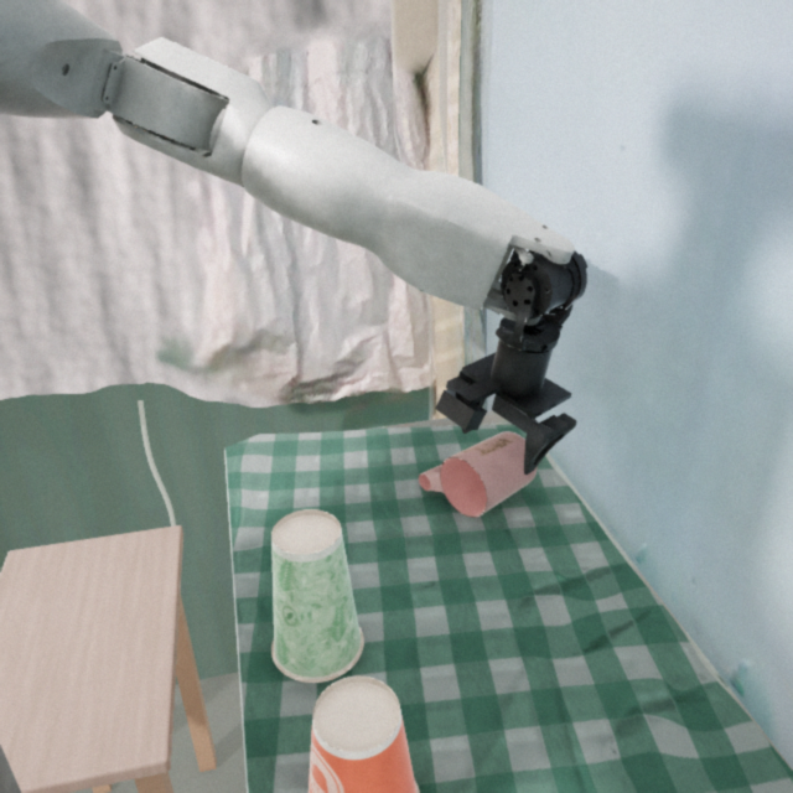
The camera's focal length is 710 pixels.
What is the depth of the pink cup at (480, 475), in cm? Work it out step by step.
Actual span: about 7.2 cm
Opposite edges: (465, 449), (497, 504)
Apparent span = sqrt((497 - 465)^2 + (504 - 449)^2) = 64 px
Distance from the camera = focal length * actual span / apparent span = 710 * 7.2 / 64 = 79.9 cm
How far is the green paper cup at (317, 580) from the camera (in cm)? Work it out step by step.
Actual span: about 15.4 cm
Opposite edges: (317, 510), (317, 682)
Apparent span = 682 - 510 = 172 px
Distance from the camera = focal length * actual span / apparent span = 710 * 15.4 / 172 = 63.6 cm
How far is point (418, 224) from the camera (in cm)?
67.3
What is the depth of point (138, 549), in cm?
109.6
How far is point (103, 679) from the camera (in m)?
0.885
